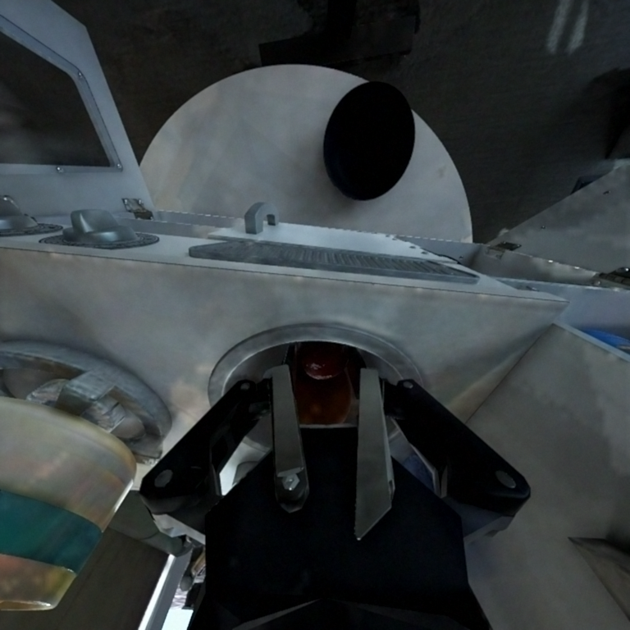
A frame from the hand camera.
Who's closer to the camera, the point at x=297, y=44 or the black bowl at pixel x=372, y=112? Reply in plain English. I'd say the black bowl at pixel x=372, y=112.
Who's closer to the camera, the point at x=382, y=159 or the point at x=65, y=501? Reply in plain English. I'd say the point at x=65, y=501.
Who's closer to the camera, the point at x=431, y=426 or the point at x=173, y=339? Reply in plain English. I'd say the point at x=431, y=426.
What's the depth of the point at x=357, y=334 in this frame in cm? Reply in plain English. About 11.2 centimetres from the camera.
If I'm looking through this camera, how far away is the point at x=501, y=438 in cm? Reply in plain English. It's about 12.9 centimetres away.
